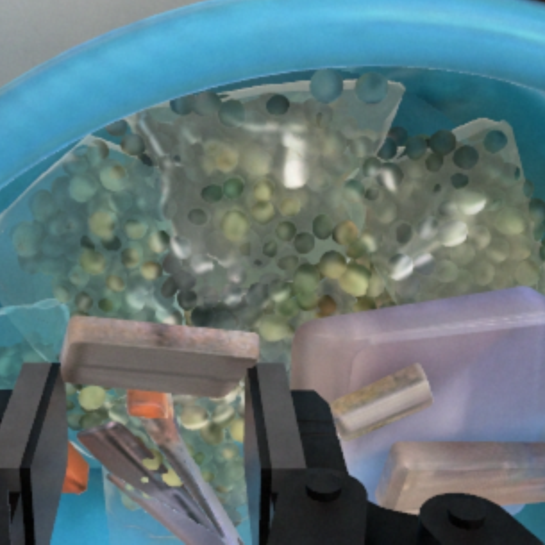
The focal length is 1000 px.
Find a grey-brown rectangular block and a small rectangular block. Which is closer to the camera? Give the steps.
Grey-brown rectangular block: at (111, 351), depth ≈ 16.8 cm
Small rectangular block: at (356, 419), depth ≈ 25.1 cm
Compare the depths: 16.8 < 25.1
Answer: grey-brown rectangular block
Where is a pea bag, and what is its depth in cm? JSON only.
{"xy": [102, 258], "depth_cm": 25.4}
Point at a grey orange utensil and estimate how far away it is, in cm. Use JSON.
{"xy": [206, 519], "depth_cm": 29.3}
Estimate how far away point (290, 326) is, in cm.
25.6
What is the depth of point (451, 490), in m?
0.276
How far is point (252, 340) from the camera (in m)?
0.172
